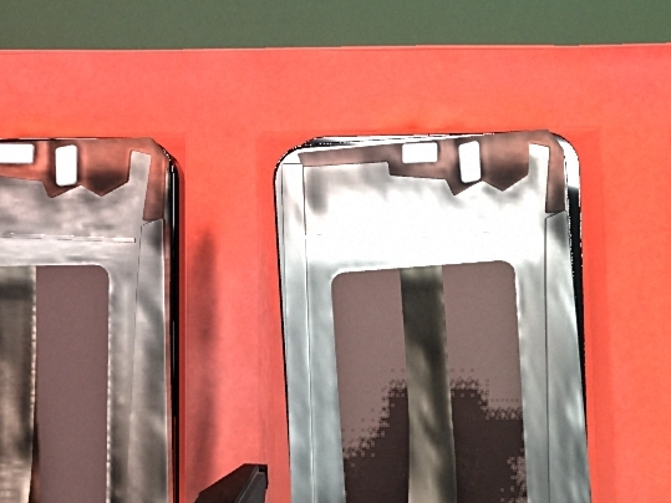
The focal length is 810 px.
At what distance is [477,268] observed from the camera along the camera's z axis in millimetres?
198

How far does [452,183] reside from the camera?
19.6cm

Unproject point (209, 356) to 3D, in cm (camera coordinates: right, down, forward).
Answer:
(-3.0, 2.6, 20.2)

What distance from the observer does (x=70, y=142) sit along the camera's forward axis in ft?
0.670

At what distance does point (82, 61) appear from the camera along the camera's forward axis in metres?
0.207

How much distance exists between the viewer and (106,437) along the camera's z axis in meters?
0.205

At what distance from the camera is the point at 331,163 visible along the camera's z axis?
0.653 ft

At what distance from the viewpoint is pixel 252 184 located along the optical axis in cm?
20.4

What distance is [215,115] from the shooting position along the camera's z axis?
20.5 centimetres

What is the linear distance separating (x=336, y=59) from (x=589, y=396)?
10.8cm

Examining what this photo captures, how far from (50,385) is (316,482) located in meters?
0.070

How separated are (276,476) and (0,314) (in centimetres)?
7.9

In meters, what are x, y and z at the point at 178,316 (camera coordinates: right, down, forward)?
(-0.039, 0.016, 0.207)

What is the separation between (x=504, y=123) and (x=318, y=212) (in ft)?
0.169
